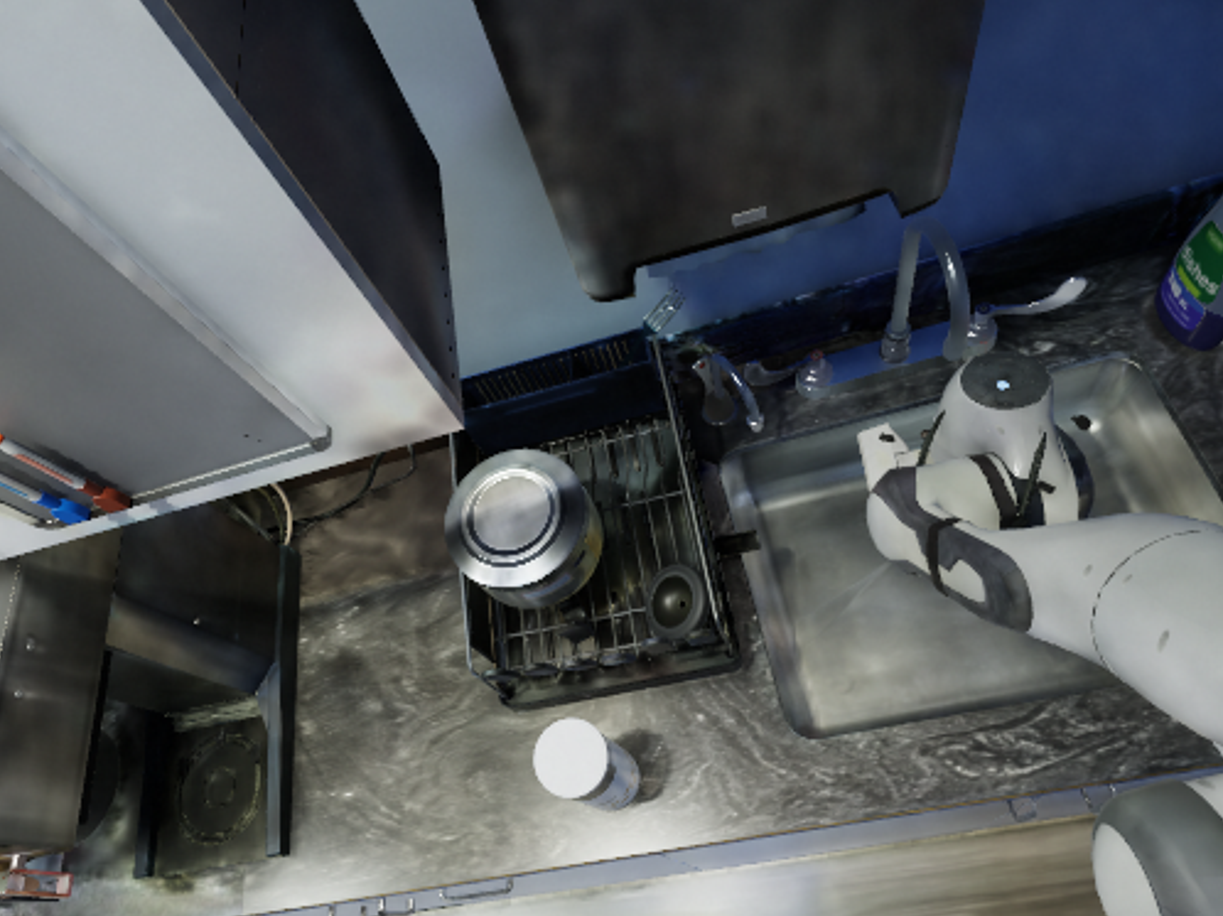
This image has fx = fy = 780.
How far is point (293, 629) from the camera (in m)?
1.133
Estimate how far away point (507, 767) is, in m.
0.971
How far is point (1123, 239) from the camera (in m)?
0.980
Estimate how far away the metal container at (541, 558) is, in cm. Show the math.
Real size ≈ 18.1 cm
Opposite edges: (456, 486), (593, 568)
Apparent size = √((593 - 456)² + (568 - 486)²) = 160 px
Distance from the camera = focal length × real size / apparent size = 780 × 18.1 / 160 = 88.2 cm
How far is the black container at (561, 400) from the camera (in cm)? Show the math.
Real size ≈ 11.3 cm
Opposite edges: (549, 354), (570, 434)
Apparent size = √((570 - 549)² + (434 - 354)²) = 83 px
Distance from the camera = focal length × real size / apparent size = 780 × 11.3 / 83 = 106.2 cm
